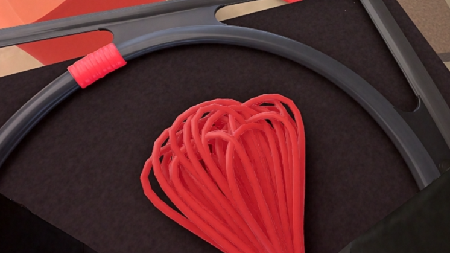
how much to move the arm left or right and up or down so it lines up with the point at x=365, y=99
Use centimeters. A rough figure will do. Just 9 cm to the right and 4 cm up.
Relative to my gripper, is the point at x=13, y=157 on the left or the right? Going by the photo, left.
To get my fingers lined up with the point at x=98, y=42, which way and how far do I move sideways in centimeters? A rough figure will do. 17 cm to the left or so.
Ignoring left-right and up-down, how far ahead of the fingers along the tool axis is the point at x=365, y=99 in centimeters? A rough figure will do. That'd be 10 cm.
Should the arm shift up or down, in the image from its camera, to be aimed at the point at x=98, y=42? Should be up.
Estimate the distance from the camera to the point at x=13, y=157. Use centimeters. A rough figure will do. Around 17 cm.
